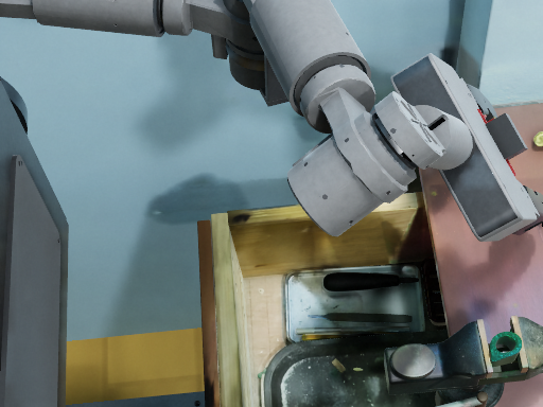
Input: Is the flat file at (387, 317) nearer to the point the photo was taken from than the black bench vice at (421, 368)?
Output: No.
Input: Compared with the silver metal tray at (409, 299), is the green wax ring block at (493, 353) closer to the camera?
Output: Yes.
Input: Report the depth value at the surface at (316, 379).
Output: 142 cm.
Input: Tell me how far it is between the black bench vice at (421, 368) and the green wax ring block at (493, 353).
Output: 8 cm.
